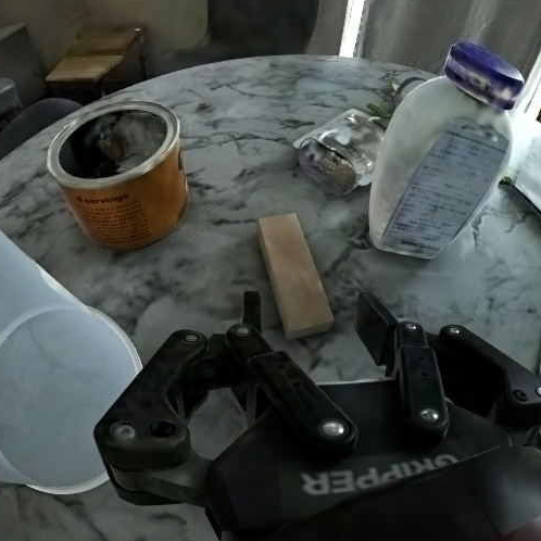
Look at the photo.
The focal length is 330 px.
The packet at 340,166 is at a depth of 9 inches.
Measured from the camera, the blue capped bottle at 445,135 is 5 inches away.
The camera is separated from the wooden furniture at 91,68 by 47 inches.
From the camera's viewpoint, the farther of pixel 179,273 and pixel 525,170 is pixel 525,170.
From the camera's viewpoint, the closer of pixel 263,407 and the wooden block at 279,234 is pixel 263,407.
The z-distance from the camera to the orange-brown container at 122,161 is 8 inches.
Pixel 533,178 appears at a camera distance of 10 inches.
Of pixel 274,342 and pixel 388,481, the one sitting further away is pixel 274,342.
